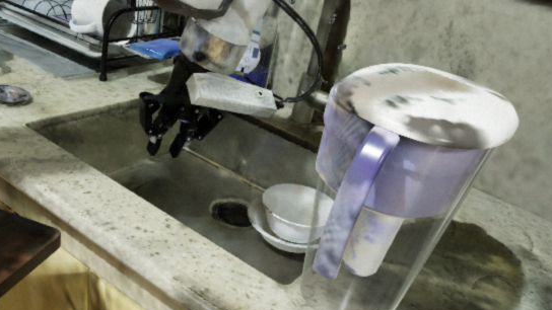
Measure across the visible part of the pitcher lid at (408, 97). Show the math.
Real span ≈ 14.5 cm
Edges: (345, 77), (514, 133)
Apparent span = √((514 − 345)² + (133 − 77)²) = 178 px
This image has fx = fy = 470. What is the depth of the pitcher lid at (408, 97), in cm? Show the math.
Depth = focal length × real span ÷ apparent span = 470 × 14.5 ÷ 178 = 38.3 cm
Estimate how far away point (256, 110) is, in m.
0.649
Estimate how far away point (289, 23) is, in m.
0.998
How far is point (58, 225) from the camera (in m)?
0.669
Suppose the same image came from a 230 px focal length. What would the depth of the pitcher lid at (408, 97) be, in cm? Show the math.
Depth = focal length × real span ÷ apparent span = 230 × 14.5 ÷ 178 = 18.7 cm
